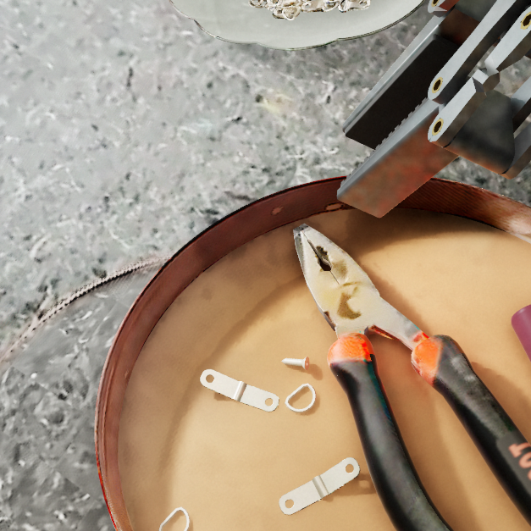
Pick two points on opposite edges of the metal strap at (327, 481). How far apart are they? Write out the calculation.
True size: about 3.6 cm
Edges: (281, 509), (359, 464)
Size in pixels = sqrt((359 - 281)^2 + (509 - 464)^2) = 90 px
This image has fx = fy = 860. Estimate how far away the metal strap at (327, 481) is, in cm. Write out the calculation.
Distance = focal length * true size / size in pixels = 860 * 3.6 / 90 = 34.4 cm
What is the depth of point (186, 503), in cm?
35.6
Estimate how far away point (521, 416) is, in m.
0.346
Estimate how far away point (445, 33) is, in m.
0.318
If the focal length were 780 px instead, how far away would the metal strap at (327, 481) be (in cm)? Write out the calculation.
Distance = focal length * true size / size in pixels = 780 * 3.6 / 90 = 31.2 cm
